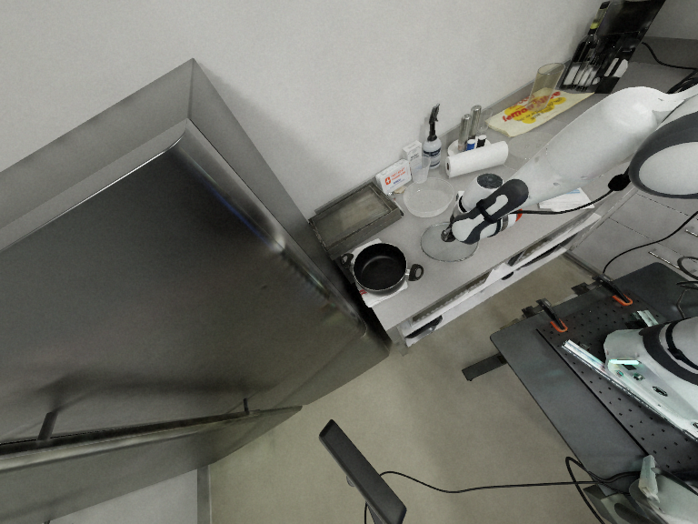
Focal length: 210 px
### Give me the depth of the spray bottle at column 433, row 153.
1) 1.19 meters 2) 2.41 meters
1

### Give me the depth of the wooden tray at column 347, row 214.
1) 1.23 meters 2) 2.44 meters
1

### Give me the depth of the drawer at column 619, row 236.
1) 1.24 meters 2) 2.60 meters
1

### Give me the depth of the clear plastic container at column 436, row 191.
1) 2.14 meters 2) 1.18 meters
2

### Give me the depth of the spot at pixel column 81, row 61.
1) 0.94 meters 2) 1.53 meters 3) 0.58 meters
3

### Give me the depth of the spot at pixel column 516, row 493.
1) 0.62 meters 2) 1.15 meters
2

